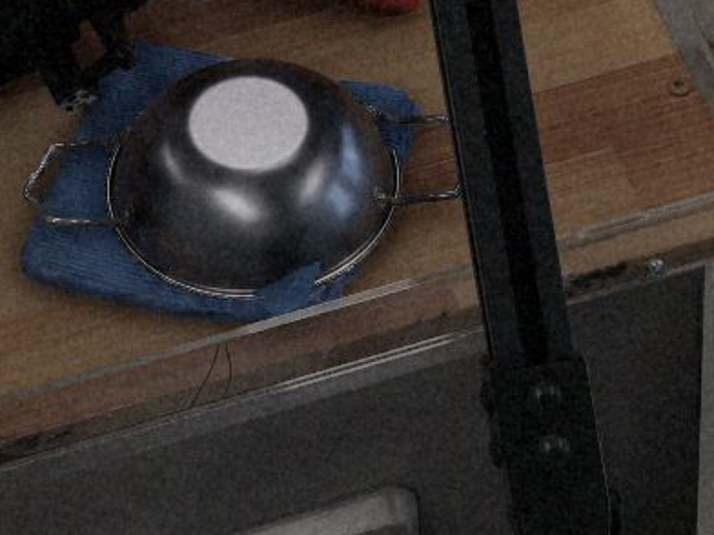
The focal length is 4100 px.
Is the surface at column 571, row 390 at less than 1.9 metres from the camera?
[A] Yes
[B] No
A
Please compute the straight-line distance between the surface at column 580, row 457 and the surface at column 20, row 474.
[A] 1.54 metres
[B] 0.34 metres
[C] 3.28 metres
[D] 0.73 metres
B
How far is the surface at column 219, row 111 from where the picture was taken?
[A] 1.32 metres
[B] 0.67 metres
A
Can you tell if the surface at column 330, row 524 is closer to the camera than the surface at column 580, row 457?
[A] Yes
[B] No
B
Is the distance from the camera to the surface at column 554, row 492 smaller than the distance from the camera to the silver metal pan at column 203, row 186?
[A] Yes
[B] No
A
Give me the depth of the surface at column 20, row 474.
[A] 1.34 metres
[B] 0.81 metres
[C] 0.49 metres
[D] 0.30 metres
A
